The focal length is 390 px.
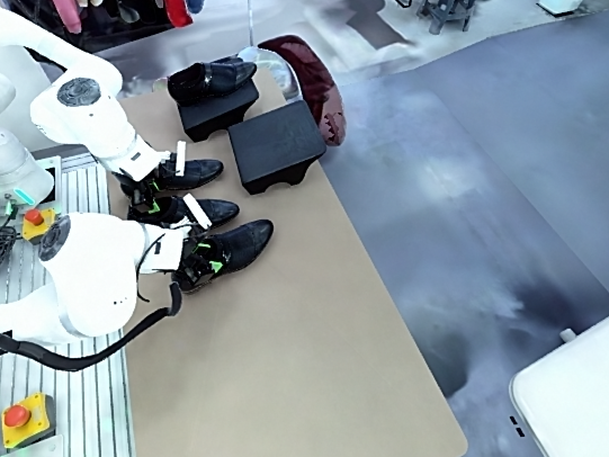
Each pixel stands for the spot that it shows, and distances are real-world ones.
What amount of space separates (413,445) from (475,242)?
1441 millimetres

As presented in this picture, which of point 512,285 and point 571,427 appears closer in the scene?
point 571,427

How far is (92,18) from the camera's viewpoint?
1.708 metres

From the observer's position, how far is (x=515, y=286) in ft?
6.536

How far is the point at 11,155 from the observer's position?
0.993m

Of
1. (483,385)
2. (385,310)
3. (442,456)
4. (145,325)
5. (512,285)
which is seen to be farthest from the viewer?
(512,285)

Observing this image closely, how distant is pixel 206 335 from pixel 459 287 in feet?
4.661

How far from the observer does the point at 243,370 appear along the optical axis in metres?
0.894

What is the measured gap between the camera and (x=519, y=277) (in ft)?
6.609

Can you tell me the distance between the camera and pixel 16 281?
1.073m

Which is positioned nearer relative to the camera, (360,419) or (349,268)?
(360,419)

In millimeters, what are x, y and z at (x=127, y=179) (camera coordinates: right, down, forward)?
(-361, -109, 764)

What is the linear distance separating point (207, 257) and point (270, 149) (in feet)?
1.091

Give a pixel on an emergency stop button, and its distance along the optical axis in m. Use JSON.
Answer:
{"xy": [20, 433], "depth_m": 0.881}

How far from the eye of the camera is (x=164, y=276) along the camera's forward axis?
3.184 ft

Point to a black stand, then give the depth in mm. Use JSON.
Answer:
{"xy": [286, 152], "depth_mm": 1037}

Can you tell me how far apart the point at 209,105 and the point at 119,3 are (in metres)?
1.066

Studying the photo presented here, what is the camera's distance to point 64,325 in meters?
0.568

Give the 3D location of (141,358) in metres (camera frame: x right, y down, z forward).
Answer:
(-0.353, 0.258, 0.890)
